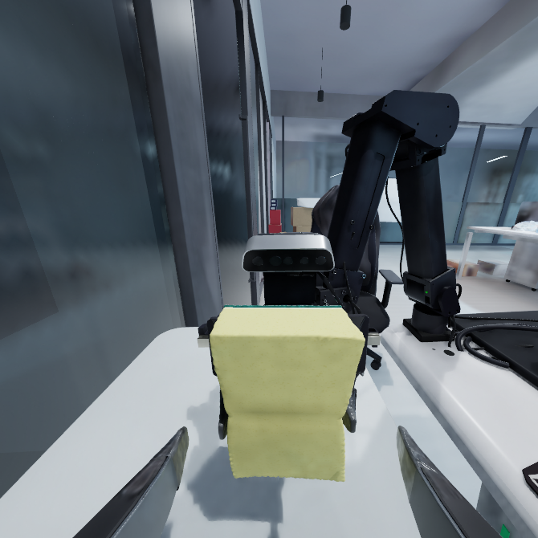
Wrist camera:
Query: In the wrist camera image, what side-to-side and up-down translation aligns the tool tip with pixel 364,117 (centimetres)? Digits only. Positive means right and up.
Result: [8.5, 20.0]
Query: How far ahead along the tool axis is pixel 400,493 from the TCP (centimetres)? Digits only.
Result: 8.8
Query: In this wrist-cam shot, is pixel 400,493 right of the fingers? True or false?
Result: True.
